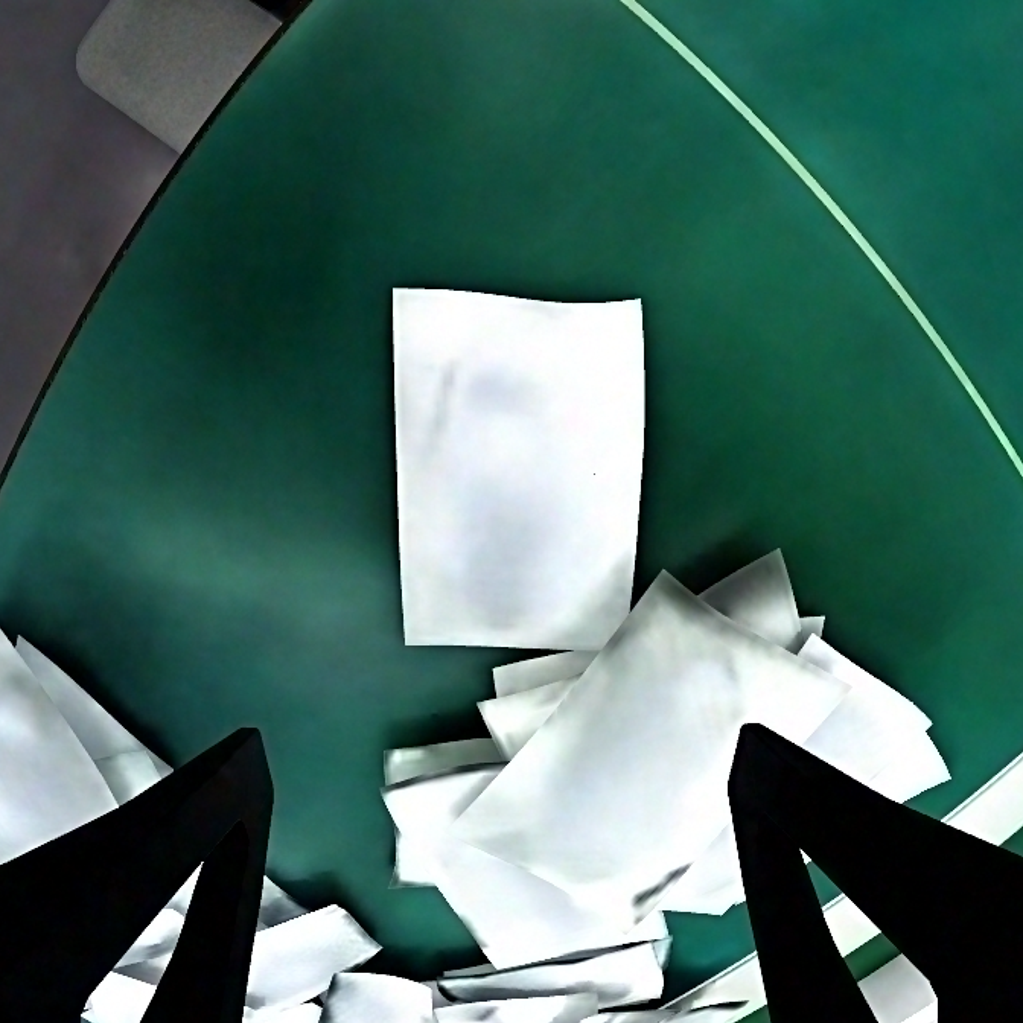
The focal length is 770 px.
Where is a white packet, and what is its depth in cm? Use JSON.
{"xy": [504, 553], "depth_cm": 17.4}
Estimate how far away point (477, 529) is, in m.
0.171
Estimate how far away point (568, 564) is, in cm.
17.7
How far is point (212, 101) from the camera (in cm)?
55.2
